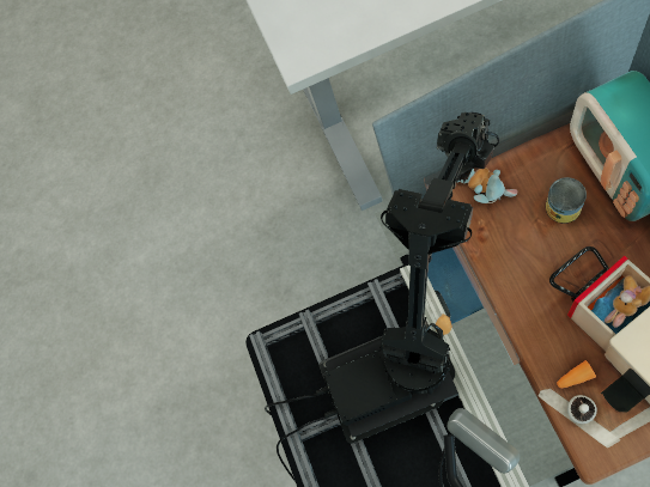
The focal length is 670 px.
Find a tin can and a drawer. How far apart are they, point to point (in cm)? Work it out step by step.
Tin can: pixel (571, 194), depth ≈ 117.6 cm
Drawer: pixel (626, 269), depth ≈ 110.8 cm
Difference in the image plane ≈ 15.2 cm
Depth difference = 117.6 − 110.8 = 6.8 cm
Distance = √(difference in the image plane² + depth difference²) = √(15.2² + 6.8²) = 16.7 cm
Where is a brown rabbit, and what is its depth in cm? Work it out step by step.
Pixel: (623, 305)
Edge pixels: (619, 325), (639, 286)
Size in the image = √((639 − 619)² + (325 − 286)²) = 44 px
Real size ≈ 7.0 cm
Distance = focal length × real size / size in the image = 670 × 7.0 / 44 = 106.6 cm
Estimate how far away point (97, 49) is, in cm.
230.4
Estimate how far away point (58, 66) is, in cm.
229.9
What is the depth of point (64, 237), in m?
2.077
